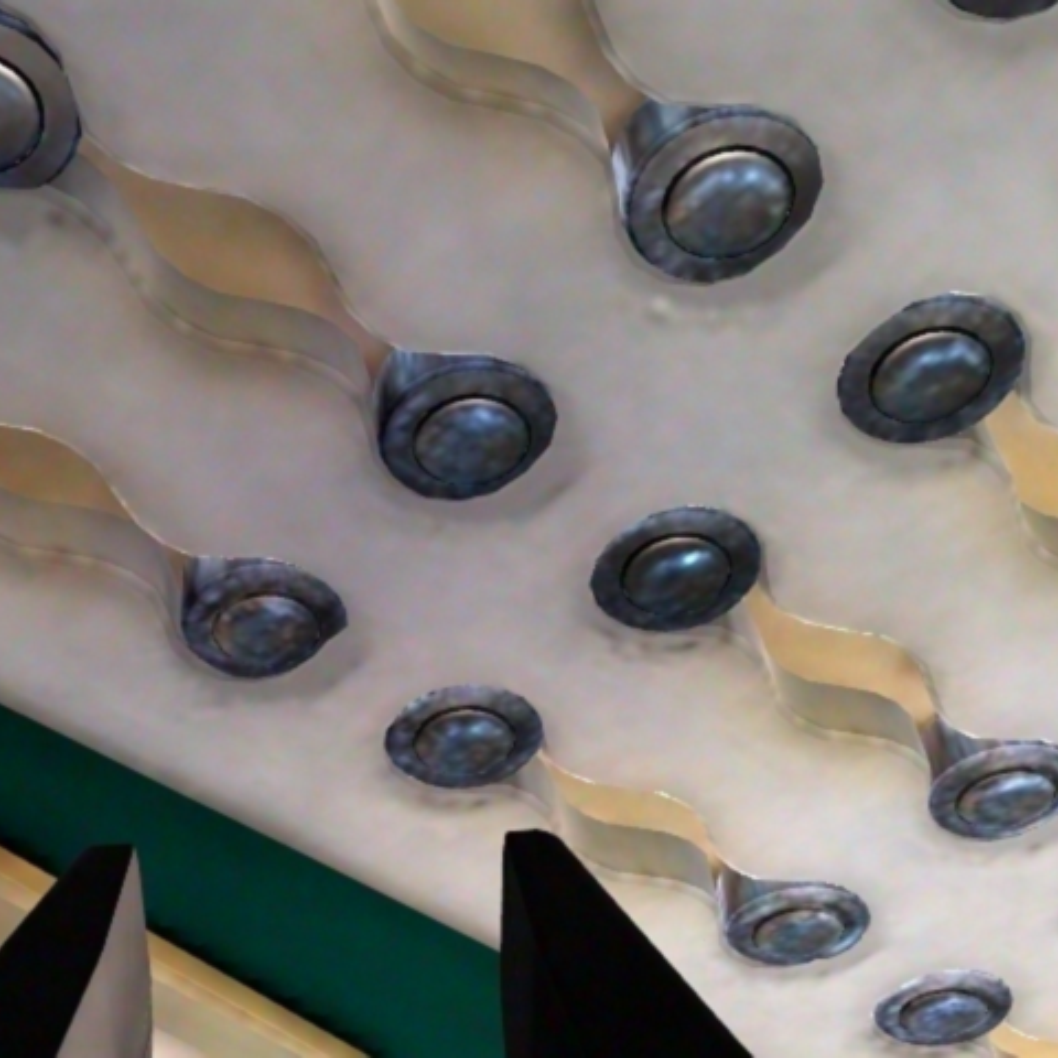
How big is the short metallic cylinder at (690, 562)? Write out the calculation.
True size ~ 1.2 cm
Endpoints: (600, 608), (751, 532)
Size in pixels = sqrt((751 - 600)**2 + (608 - 532)**2) = 169 px
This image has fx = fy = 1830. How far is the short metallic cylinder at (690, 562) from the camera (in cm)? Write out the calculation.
Distance from the camera = focal length * true size / size in pixels = 1830 * 1.2 / 169 = 13.0 cm
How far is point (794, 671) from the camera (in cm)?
14.5
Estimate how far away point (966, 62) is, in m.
0.104
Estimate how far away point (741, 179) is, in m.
0.108
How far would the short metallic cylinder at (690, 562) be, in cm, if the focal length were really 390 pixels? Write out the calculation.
Distance from the camera = focal length * true size / size in pixels = 390 * 1.2 / 169 = 2.8 cm
